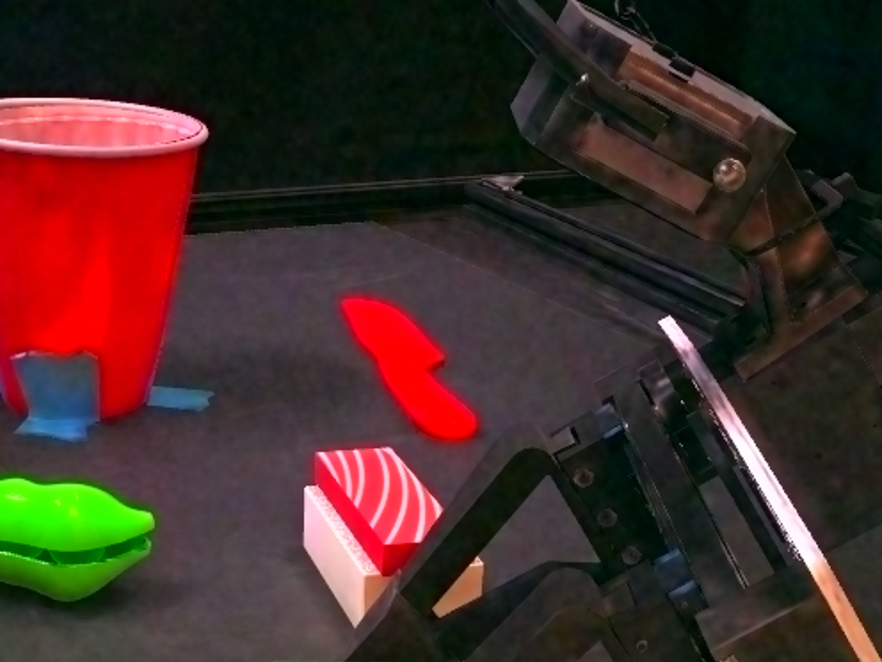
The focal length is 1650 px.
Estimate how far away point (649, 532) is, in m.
0.407
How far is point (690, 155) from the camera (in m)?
0.298
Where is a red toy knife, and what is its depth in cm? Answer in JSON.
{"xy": [399, 355], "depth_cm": 73.5}
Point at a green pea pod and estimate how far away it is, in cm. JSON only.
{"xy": [41, 520], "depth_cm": 49.1}
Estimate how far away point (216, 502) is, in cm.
58.4
